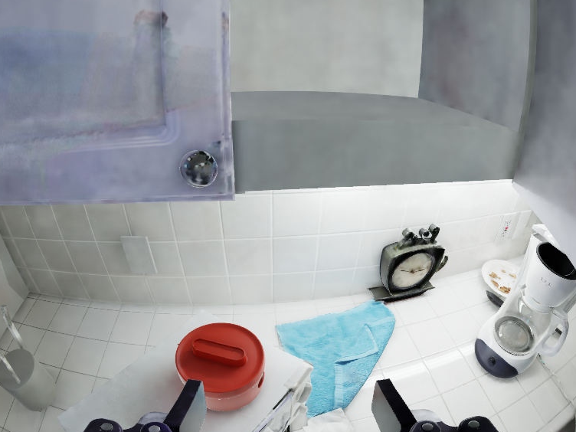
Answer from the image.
Up-down offset from the TCP line to the surface at (193, 125), per the wrist camera?
A) 0.161 metres down B) 0.161 metres up
=> B)
Relative to the fingertips, is the surface at (164, 363) or the round red container at pixel (214, 345) nearer?
A) the round red container at pixel (214, 345) B) the surface at (164, 363)
=> A)
How far away along the pointing direction is the surface at (128, 421) from the gripper fingertips?
A) 0.256 metres B) 0.141 metres
=> B)
My camera shows the surface at (128, 421); should I move up or down in this frame to point straight at it?
A) up B) down
=> B)
